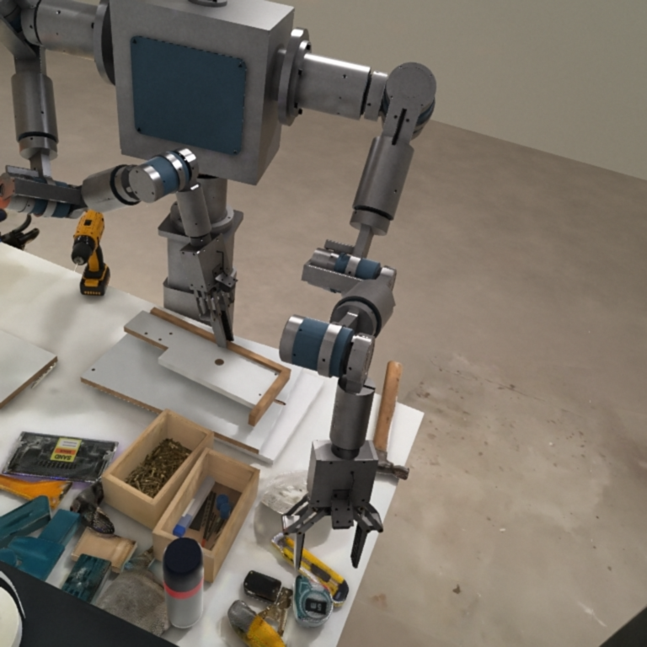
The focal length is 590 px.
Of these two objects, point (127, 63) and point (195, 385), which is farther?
point (195, 385)

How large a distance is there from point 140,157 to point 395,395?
2.290 feet

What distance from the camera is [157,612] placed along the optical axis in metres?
0.85

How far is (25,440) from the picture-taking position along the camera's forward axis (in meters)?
1.03

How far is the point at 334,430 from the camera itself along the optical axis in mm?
733

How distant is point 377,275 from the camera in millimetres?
960

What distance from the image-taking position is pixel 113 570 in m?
0.90

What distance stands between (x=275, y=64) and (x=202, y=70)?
0.12 m

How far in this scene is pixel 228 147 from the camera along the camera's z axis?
107.9 centimetres

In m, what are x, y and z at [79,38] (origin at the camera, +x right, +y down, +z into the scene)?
(-0.434, -0.508, 1.052)

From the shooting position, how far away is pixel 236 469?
992mm

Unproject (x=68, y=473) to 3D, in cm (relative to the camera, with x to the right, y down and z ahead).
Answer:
(-43.1, 25.3, 100.0)

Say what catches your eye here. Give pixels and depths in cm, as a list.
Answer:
- white notched board (178, 334): 120.3 cm
- yellow cordless drill (90, 219): 128.9 cm

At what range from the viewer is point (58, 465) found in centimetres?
100.8

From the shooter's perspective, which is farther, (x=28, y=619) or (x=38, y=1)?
(x=38, y=1)

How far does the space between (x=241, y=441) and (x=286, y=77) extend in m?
0.64

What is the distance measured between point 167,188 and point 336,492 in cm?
53.6

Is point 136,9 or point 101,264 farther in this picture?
point 101,264
